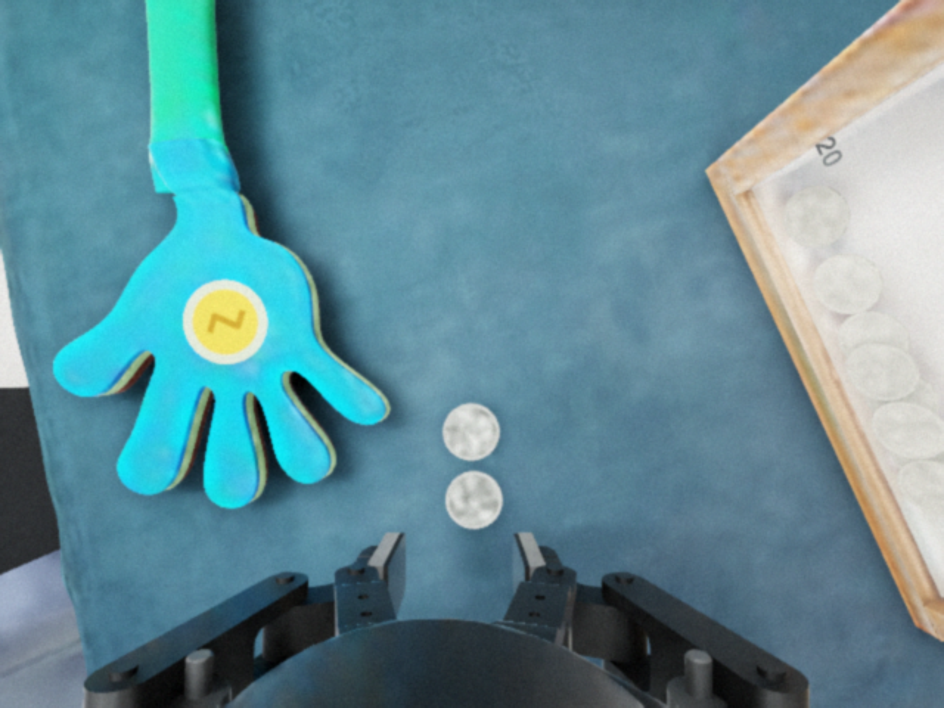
Operator: how far up or down should you move the gripper, in its own frame, to line up on the spot at pixel 96,232?
A. 0.131 m down B. 0.131 m up
Robot: B
Operator: fingertips to the spot at pixel 602,313, forward component along the approach axis only?
A. 0.045 m B. 0.076 m C. 0.027 m D. 0.128 m
Robot: A
Operator: What's the approach-axis offset to the spot at pixel 96,232 from the fingertips?
A. 0.022 m B. 0.045 m C. 0.011 m
Robot: B
Operator: how far ahead along the gripper direction is the spot at pixel 764,242
A. 0.032 m B. 0.019 m
Robot: A
Operator: To line the tool tip up with the spot at pixel 602,313, do you move up or down in the image?
A. down B. up
Robot: B
Operator: Gripper needs to face the spot at pixel 764,242. What's the shift across and up/down?
A. 0.128 m left, 0.123 m up B. 0.128 m right, 0.123 m up C. 0.128 m left, 0.123 m down D. 0.128 m right, 0.123 m down
Robot: B
Operator: Checking alignment with the spot at pixel 602,313: does the arm go left or right?
A. right B. left
Robot: A
